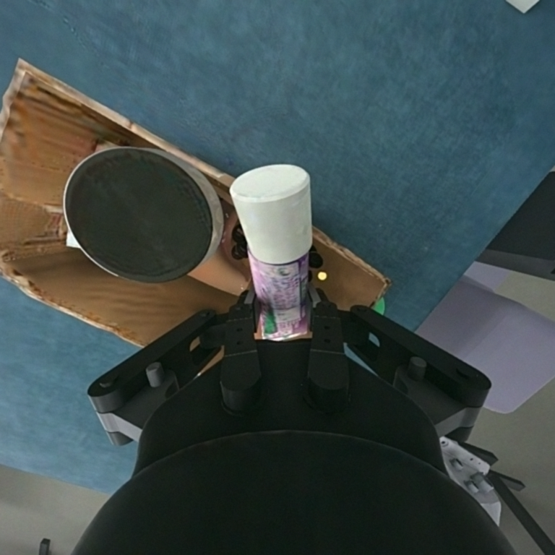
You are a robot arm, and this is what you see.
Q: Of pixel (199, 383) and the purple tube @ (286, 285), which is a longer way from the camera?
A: The purple tube @ (286, 285), by depth.
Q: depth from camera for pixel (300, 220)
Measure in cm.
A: About 8.2 centimetres.
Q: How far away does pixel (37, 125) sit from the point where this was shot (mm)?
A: Close to 113 millimetres.
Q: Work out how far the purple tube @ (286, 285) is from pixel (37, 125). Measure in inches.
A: It comes to 6.7 inches.
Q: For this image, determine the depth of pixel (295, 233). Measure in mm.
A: Somewhere near 84 millimetres.
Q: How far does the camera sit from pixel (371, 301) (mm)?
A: I'd estimate 129 millimetres.
